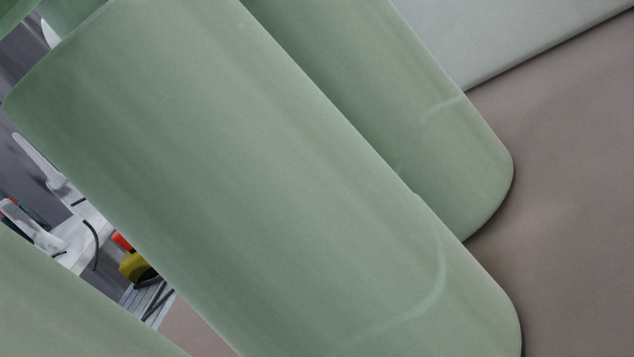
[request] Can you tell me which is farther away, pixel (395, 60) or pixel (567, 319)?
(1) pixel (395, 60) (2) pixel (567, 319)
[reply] (1) pixel (395, 60)
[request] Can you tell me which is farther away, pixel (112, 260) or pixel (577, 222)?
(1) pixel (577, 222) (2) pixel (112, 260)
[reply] (2) pixel (112, 260)
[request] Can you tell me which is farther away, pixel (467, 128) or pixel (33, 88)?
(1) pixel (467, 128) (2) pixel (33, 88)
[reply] (1) pixel (467, 128)
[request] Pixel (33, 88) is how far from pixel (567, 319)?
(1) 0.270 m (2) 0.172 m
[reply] (2) 0.172 m
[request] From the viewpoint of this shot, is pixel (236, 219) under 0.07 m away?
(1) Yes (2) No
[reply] (2) No
